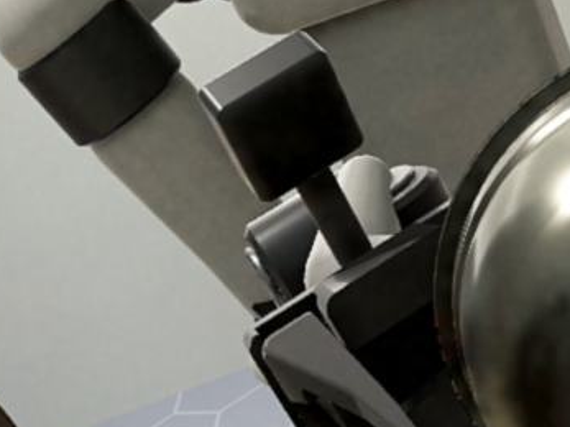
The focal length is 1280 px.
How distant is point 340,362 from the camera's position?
1.252ft

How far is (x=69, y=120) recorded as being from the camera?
82.3cm

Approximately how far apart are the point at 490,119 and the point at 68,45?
0.276 m

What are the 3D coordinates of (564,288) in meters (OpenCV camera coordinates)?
(0.063, 0.017, 0.287)

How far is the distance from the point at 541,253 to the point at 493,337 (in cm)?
2.6

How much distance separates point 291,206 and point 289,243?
2.3cm

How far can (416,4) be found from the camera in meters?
0.828

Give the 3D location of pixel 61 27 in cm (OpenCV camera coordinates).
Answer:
(-13.4, -11.3, 79.5)

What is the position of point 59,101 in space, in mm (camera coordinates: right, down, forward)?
(-139, -70, 815)

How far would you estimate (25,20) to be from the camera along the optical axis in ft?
2.606

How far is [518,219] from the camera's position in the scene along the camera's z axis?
304mm

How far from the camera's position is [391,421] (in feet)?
1.161

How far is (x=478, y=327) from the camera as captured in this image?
31.3 centimetres

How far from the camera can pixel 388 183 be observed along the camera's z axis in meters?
0.525

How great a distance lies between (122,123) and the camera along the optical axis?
2.675ft
